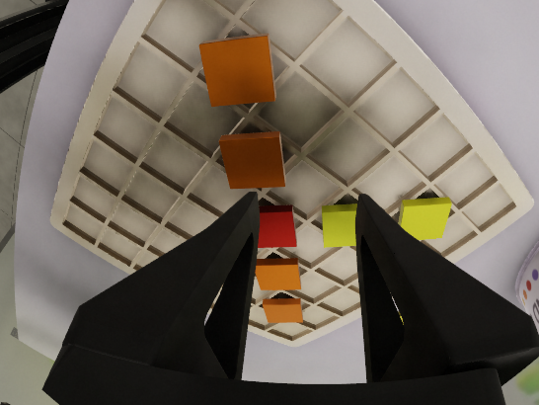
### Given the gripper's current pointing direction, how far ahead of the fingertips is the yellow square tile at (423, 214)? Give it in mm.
~29 millimetres

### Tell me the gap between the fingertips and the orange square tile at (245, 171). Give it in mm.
~39 millimetres

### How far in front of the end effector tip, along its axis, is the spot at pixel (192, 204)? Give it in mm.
~33 millimetres

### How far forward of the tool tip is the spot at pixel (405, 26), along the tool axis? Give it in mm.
~40 millimetres

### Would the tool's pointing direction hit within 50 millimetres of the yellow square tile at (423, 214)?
no

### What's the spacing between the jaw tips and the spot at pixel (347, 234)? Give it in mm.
~56 millimetres

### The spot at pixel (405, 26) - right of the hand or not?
yes

